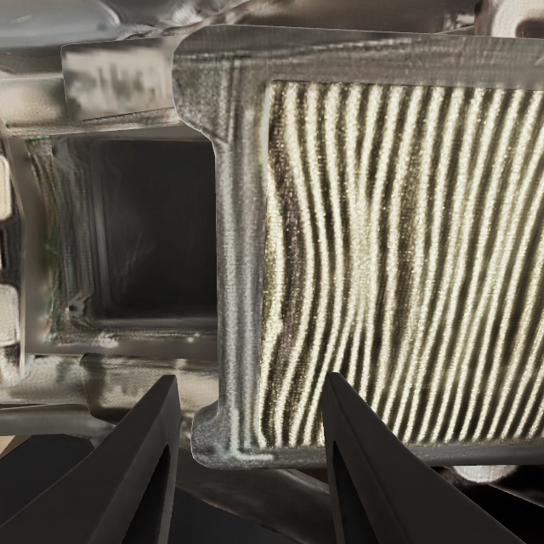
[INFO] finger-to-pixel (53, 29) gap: 9.8 inches
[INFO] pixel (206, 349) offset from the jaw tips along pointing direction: 7.2 inches
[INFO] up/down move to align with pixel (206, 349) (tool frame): Down: 5.6 inches
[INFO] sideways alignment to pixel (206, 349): Left: 1.4 inches
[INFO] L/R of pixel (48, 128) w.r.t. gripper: Left
